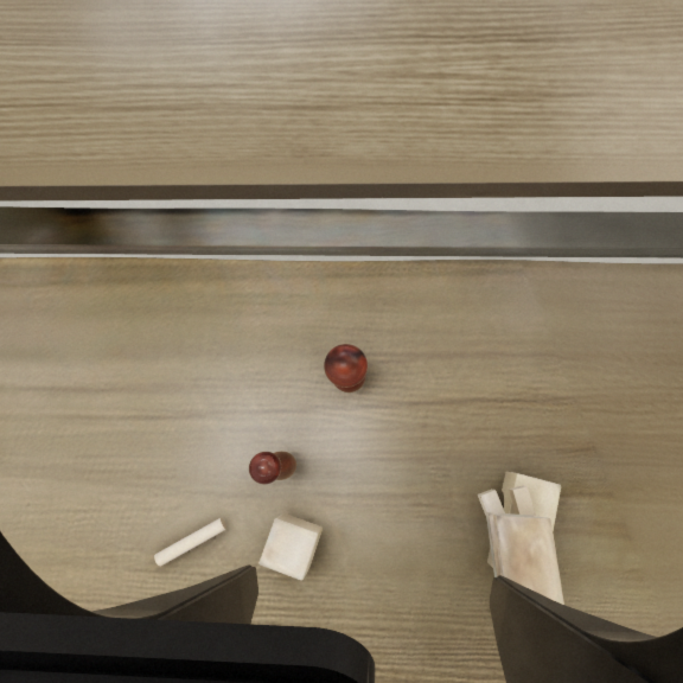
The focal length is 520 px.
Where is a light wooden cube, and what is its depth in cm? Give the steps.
Location: (282, 541)
Edges: (281, 572), (300, 519)
Size in pixels = √((300 - 281)² + (572 - 519)²) = 56 px
Real size ≈ 3.4 cm
Distance = focal length × real size / size in pixels = 520 × 3.4 / 56 = 31.6 cm
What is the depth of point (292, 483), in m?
0.358
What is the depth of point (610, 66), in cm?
27.5
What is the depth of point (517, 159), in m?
0.265
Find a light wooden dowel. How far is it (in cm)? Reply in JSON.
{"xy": [197, 541], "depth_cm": 34.3}
